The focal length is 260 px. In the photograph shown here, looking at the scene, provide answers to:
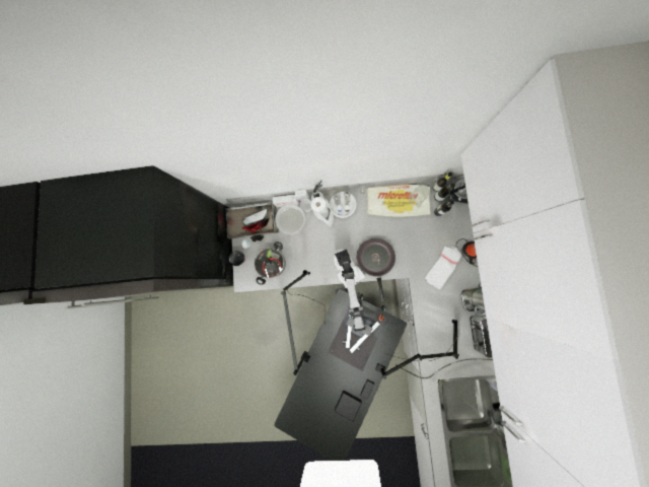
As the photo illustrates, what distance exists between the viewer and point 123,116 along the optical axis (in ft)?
3.59

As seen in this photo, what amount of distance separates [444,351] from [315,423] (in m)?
1.15

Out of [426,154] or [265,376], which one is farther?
[265,376]

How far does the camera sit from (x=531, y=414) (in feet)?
4.13

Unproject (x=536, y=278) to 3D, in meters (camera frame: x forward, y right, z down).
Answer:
(1.135, 0.917, 0.151)

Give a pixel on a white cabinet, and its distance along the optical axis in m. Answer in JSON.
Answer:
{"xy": [532, 157], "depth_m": 1.091}

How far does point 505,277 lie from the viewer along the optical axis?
1.36m

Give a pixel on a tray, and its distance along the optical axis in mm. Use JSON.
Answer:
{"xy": [242, 212], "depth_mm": 2286}

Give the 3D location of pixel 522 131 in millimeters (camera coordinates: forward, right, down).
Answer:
(1135, 855, -483)

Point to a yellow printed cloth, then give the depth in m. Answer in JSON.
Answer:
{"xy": [387, 205], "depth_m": 2.225}

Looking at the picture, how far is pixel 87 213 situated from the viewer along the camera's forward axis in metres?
1.55

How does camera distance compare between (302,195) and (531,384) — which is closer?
(531,384)

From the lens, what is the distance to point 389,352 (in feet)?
6.77

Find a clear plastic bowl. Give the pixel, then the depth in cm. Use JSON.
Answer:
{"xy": [292, 221], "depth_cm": 227.4}

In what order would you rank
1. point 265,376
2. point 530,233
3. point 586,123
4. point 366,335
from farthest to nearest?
point 265,376
point 366,335
point 530,233
point 586,123

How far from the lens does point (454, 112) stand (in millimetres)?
1271

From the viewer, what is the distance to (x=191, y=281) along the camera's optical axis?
5.856 feet

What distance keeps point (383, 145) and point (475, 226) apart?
0.75m

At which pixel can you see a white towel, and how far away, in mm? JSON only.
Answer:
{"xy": [437, 275], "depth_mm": 2120}

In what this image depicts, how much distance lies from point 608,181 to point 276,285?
2011 mm

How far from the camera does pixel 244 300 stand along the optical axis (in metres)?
3.19

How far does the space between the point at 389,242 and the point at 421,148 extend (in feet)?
2.67

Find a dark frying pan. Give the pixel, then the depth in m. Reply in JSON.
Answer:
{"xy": [381, 260], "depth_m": 2.179}
